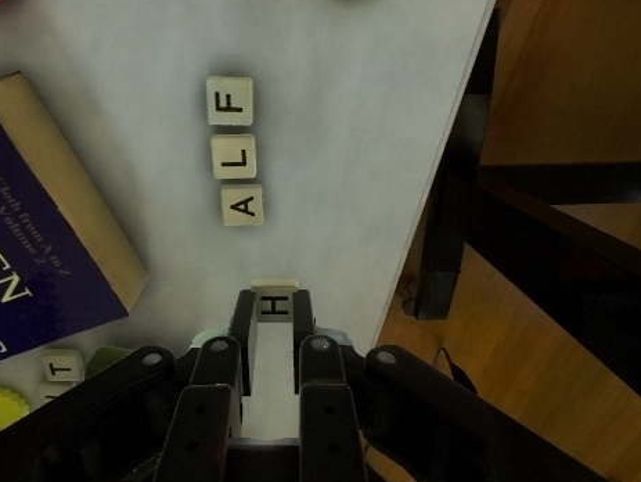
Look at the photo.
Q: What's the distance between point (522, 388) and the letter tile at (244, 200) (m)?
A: 1.283m
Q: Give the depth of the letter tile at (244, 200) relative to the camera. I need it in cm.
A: 16.3cm
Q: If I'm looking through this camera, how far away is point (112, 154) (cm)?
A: 15.1cm
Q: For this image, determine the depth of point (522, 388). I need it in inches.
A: 46.6in
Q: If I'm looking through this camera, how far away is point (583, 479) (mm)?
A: 75mm
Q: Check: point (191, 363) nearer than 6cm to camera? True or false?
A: False
